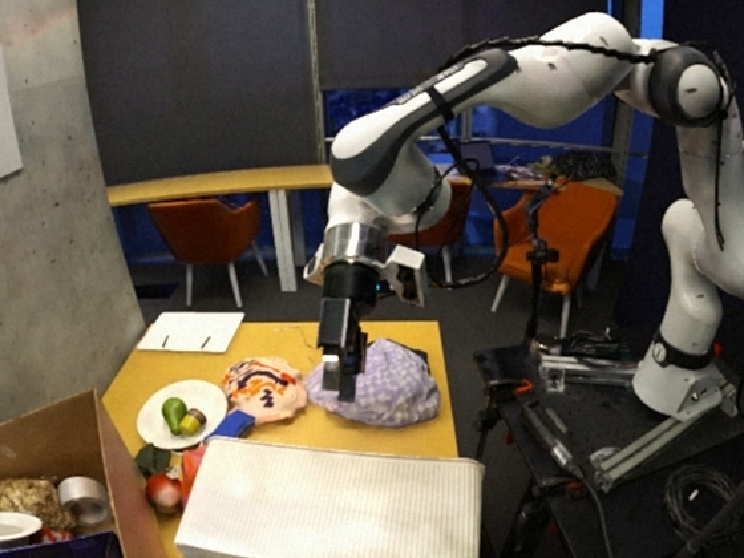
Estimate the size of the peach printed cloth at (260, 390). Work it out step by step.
Physical size ~ 18.3 cm
Edges: (229, 401), (302, 376)
Size in pixels = sqrt((302 - 229)**2 + (401 - 376)**2) = 77 px
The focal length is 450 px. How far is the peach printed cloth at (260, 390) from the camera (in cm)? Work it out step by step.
Distance from the camera = focal length * physical size / size in pixels = 450 * 18.3 / 77 = 106.9 cm
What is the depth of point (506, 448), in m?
1.82
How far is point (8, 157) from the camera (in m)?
0.67
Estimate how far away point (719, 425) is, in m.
0.75
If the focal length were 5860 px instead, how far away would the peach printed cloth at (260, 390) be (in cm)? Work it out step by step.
Distance from the camera = focal length * physical size / size in pixels = 5860 * 18.3 / 77 = 1392.7 cm
